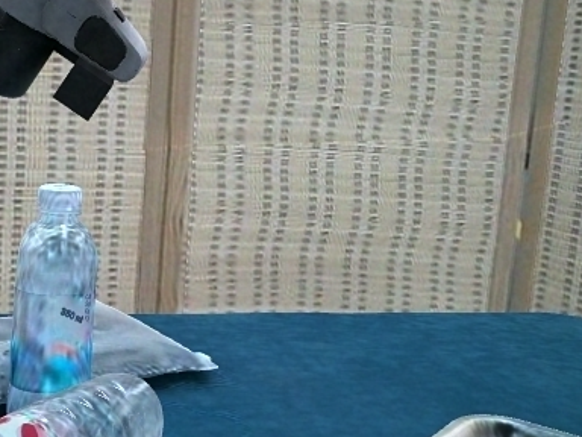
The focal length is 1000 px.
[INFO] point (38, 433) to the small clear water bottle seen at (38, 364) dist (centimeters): 12.9
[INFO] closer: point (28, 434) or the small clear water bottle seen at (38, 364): point (28, 434)
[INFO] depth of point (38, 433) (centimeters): 53.4
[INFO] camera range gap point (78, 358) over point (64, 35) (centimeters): 10.5
